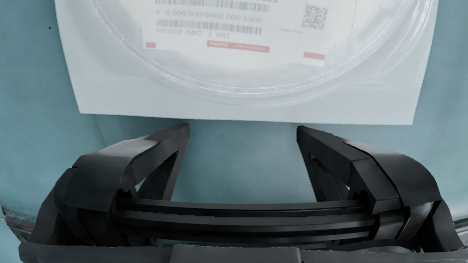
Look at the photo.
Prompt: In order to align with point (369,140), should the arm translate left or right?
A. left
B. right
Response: B

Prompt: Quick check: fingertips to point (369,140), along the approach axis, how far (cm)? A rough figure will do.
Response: 1 centimeter

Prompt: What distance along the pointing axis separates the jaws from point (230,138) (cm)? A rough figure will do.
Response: 1 centimeter

